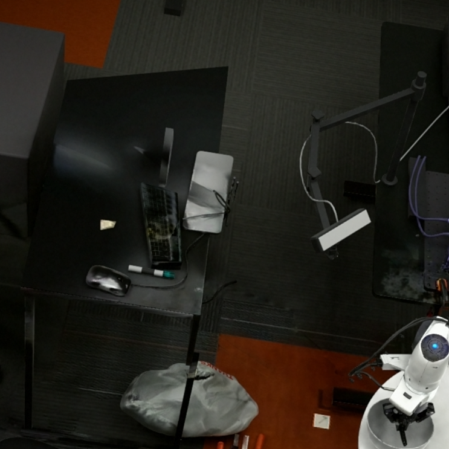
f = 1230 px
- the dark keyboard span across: 0.1 metres.
